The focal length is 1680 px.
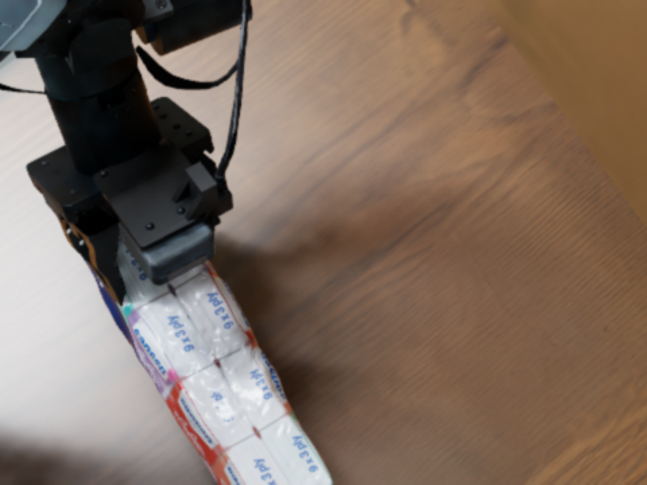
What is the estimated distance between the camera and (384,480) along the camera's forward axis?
3.709 feet

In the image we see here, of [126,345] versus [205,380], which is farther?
[126,345]

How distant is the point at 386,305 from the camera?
3.841 feet

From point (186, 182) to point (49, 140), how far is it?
0.264m

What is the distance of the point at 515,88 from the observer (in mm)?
1232

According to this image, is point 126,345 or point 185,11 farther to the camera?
point 126,345

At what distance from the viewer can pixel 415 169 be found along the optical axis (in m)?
1.206

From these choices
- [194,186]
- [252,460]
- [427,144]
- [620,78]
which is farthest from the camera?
[427,144]

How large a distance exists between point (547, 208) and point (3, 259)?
0.387 meters

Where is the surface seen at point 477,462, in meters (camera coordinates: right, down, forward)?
(0.105, 0.149, 1.139)

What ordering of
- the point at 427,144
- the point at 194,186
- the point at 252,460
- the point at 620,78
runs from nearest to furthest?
the point at 194,186 → the point at 252,460 → the point at 620,78 → the point at 427,144

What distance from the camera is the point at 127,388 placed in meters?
1.139

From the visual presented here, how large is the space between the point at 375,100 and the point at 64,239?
0.246 meters

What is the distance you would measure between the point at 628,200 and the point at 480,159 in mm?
110

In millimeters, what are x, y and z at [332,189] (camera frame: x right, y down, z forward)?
(6, -38, 1196)

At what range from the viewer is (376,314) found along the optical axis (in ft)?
3.832

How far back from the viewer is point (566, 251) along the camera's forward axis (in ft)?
3.914

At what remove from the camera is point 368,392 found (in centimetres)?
114.9

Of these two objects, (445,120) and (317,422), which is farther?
(445,120)

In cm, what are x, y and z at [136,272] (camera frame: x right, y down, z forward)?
(-11.8, 1.9, 106.2)

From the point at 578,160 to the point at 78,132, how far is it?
0.401 meters

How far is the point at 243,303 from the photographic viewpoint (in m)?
1.164

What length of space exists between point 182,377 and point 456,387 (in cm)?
20.9
